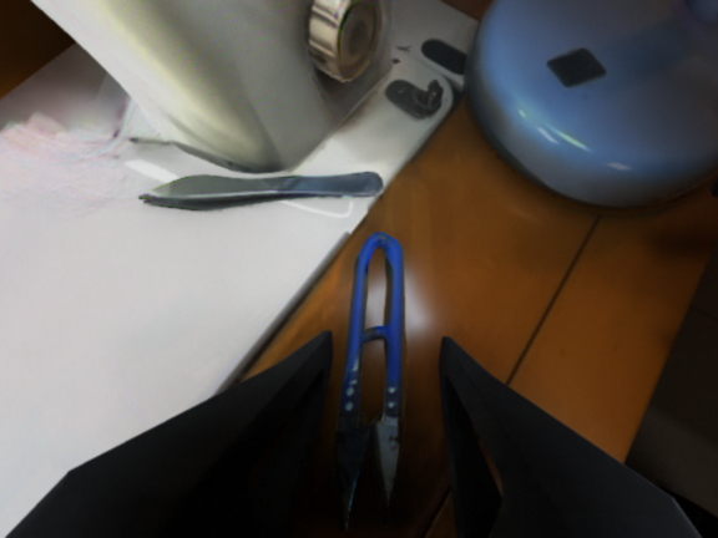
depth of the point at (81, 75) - 6.7 inches.
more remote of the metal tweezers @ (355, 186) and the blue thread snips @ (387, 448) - The metal tweezers.
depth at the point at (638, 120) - 4.2 inches.
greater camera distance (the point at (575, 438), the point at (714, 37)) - The point at (714, 37).
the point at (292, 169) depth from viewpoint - 5.6 inches.
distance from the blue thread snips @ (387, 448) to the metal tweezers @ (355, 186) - 4.3 inches.
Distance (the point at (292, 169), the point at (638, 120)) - 6.1 inches.
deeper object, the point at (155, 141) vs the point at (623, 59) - The point at (155, 141).
